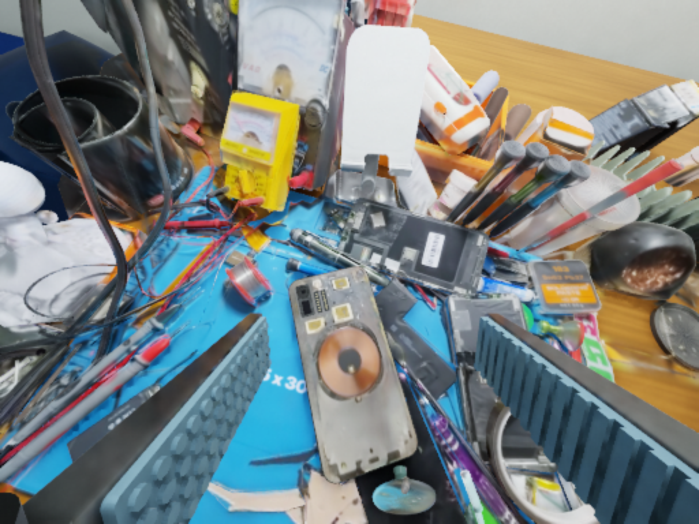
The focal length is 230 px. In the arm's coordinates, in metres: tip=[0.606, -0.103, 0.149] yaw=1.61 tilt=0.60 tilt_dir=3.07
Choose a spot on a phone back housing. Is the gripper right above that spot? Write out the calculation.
Phone back housing: at (339, 359)
Going straight down, the gripper lands at: (351, 341)
Gap right in the image ≈ -0.011 m
Gap up in the image ≈ -0.015 m
Image right, in the arm's axes = (cos(yaw), sin(yaw)) = (cos(1.61), sin(1.61)) = (-0.039, 0.999)
Image up, in the arm's axes = (-sin(yaw), cos(yaw)) = (-0.999, -0.039)
Move = gap right × image right + gap up × image up = -0.011 × (-0.039, 0.999) + (-0.015) × (-0.999, -0.039) = (0.015, -0.010) m
Target = tip + move = (0.606, -0.103) + (0.015, -0.010) = (0.621, -0.113) m
Length of the move = √(0.015² + (-0.010)²) = 0.018 m
Lined up (within 0.02 m)? 0.018 < 0.02, so yes
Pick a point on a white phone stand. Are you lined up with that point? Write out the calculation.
White phone stand: at (378, 123)
Going straight down, the gripper lands at: (351, 341)
Gap right in the image ≈ 0.014 m
Gap up in the image ≈ 0.154 m
Image right, in the arm's axes = (cos(yaw), sin(yaw)) = (cos(1.61), sin(1.61)) = (-0.039, 0.999)
Image up, in the arm's axes = (-sin(yaw), cos(yaw)) = (-0.999, -0.039)
Move = gap right × image right + gap up × image up = 0.014 × (-0.039, 0.999) + 0.154 × (-0.999, -0.039) = (-0.154, 0.008) m
Target = tip + move = (0.606, -0.103) + (-0.154, 0.008) = (0.452, -0.095) m
Length of the move = √((-0.154)² + 0.008²) = 0.154 m
Lined up (within 0.02 m)? 0.154 ≥ 0.02, so no
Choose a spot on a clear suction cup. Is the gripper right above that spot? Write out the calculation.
Clear suction cup: at (389, 497)
Going straight down, the gripper lands at: (351, 341)
Gap right in the image ≈ 0.024 m
Gap up in the image ≈ -0.098 m
Image right, in the arm's axes = (cos(yaw), sin(yaw)) = (cos(1.61), sin(1.61)) = (-0.039, 0.999)
Image up, in the arm's axes = (-sin(yaw), cos(yaw)) = (-0.999, -0.039)
Move = gap right × image right + gap up × image up = 0.024 × (-0.039, 0.999) + (-0.098) × (-0.999, -0.039) = (0.097, 0.028) m
Target = tip + move = (0.606, -0.103) + (0.097, 0.028) = (0.703, -0.075) m
Length of the move = √(0.097² + 0.028²) = 0.101 m
Lined up (within 0.02 m)? 0.101 ≥ 0.02, so no
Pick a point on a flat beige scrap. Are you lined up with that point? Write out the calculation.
Flat beige scrap: at (286, 498)
Going straight down, the gripper lands at: (351, 341)
Gap right in the image ≈ -0.046 m
Gap up in the image ≈ -0.104 m
Image right, in the arm's axes = (cos(yaw), sin(yaw)) = (cos(1.61), sin(1.61)) = (-0.039, 0.999)
Image up, in the arm's axes = (-sin(yaw), cos(yaw)) = (-0.999, -0.039)
Move = gap right × image right + gap up × image up = -0.046 × (-0.039, 0.999) + (-0.104) × (-0.999, -0.039) = (0.106, -0.042) m
Target = tip + move = (0.606, -0.103) + (0.106, -0.042) = (0.712, -0.145) m
Length of the move = √(0.106² + (-0.042)²) = 0.114 m
Lined up (within 0.02 m)? 0.114 ≥ 0.02, so no
